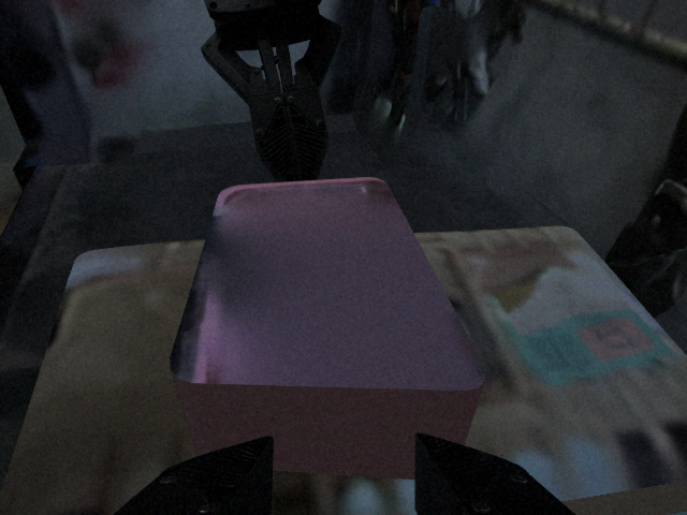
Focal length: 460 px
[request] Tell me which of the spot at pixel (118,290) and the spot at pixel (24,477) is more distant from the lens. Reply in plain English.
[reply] Comparing the spot at pixel (24,477) and the spot at pixel (118,290), the more distant object is the spot at pixel (118,290).
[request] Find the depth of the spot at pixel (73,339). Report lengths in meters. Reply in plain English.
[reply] The camera depth at the spot at pixel (73,339) is 0.258 meters.
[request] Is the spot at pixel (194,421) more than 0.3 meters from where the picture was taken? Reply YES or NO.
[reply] NO.
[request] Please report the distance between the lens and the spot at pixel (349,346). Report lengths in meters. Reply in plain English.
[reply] The estimated depth of the spot at pixel (349,346) from the camera is 0.189 meters.
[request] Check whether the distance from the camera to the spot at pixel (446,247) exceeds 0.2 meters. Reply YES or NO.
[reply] YES.
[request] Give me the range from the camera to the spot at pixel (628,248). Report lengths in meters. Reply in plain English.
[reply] The camera's distance to the spot at pixel (628,248) comes out to 0.437 meters.
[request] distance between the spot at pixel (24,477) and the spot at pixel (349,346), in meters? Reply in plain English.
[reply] Measured in 3D, the distance from the spot at pixel (24,477) to the spot at pixel (349,346) is 0.152 meters.
